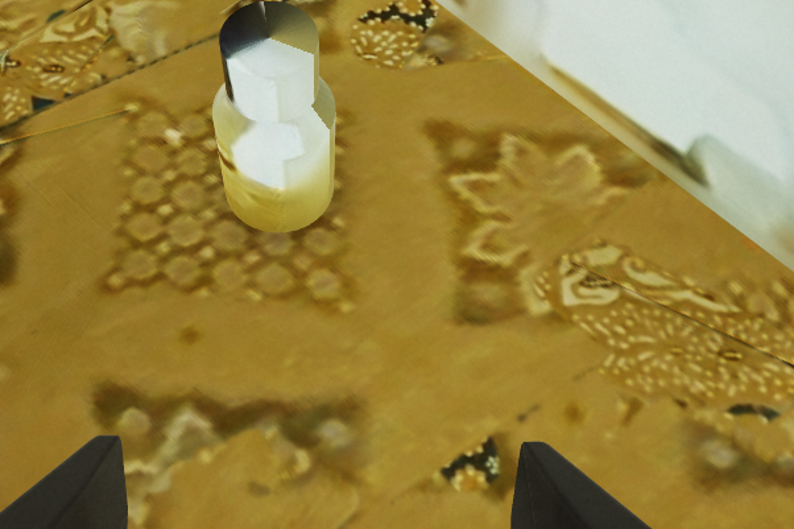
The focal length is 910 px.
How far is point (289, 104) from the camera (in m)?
0.221
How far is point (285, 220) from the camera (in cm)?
25.9
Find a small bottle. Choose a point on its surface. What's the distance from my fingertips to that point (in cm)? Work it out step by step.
Where the fingertips would meet: pixel (320, 477), depth ≈ 11.4 cm
Small bottle: pixel (282, 166), depth ≈ 23.5 cm
Ahead = object depth - fingertip depth = 23.5 - 11.4 = 12.1 cm
Right of the fingertips ≈ -1.1 cm
Down from the fingertips ≈ -4.4 cm
Straight-line distance = sqrt(ahead^2 + right^2 + down^2) = sqrt(12.1^2 + (-1.1)^2 + (-4.4)^2) = 12.9 cm
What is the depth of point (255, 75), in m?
0.211
